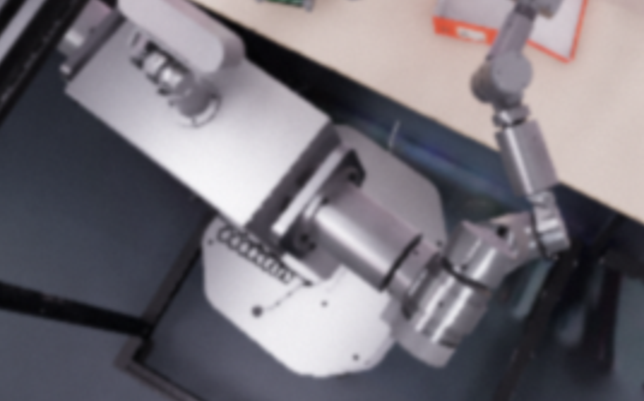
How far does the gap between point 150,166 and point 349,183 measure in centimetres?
157.6

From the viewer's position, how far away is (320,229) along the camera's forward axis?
40.70 inches

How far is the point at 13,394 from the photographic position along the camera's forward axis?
7.974 feet

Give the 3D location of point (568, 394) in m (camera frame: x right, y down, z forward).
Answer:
(0.664, 0.521, 2.156)

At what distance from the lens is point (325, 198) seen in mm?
1018

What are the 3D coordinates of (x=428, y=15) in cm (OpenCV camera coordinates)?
(23.4, -40.4, 170.7)

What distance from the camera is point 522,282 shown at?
2246 millimetres

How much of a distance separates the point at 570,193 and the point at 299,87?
2.920 feet

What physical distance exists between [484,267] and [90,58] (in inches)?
23.81

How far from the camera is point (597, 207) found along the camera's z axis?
2256 mm

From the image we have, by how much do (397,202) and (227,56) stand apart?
3.703 ft

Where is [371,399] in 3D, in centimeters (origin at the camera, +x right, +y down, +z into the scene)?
(14.0, 54.1, 224.7)

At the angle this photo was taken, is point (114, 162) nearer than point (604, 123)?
No

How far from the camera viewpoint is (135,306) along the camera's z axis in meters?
2.43

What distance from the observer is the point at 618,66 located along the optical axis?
1606 millimetres

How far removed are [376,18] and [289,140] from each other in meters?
0.81

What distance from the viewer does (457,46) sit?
66.08 inches

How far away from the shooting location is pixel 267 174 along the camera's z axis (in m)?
1.00

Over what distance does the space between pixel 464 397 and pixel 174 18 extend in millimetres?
1605
